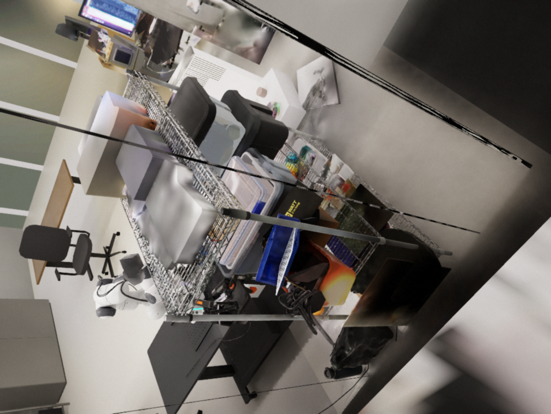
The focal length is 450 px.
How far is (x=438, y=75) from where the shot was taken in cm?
274.5

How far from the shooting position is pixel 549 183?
86.27 inches

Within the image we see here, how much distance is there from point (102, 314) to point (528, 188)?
2.305 meters

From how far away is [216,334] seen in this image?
2850 mm

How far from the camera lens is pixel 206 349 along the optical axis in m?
2.905

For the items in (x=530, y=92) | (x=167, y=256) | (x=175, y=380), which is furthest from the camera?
(x=175, y=380)

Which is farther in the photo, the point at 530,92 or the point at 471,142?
the point at 471,142

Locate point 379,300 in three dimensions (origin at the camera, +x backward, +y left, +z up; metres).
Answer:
(-2.303, -0.534, -0.481)

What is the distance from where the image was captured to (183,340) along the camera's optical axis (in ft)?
10.271

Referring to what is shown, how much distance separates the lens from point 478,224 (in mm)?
2422

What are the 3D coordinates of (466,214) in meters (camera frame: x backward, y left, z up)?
(-2.480, -1.062, -0.043)

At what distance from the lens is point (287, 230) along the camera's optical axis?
2.107 metres

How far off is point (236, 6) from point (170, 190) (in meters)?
0.840

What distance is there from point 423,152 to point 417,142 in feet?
0.294

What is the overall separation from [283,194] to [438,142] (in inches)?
41.86

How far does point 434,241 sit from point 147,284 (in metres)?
1.618

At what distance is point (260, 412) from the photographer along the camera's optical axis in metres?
3.481

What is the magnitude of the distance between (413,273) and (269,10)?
5.460 ft

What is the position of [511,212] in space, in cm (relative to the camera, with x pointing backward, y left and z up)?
(-230.3, -121.9, -2.6)

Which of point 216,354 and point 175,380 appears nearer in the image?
point 175,380

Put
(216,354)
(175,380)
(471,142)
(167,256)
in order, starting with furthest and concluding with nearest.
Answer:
(216,354) → (175,380) → (471,142) → (167,256)

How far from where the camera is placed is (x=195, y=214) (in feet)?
5.143

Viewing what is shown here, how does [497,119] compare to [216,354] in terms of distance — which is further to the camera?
[216,354]
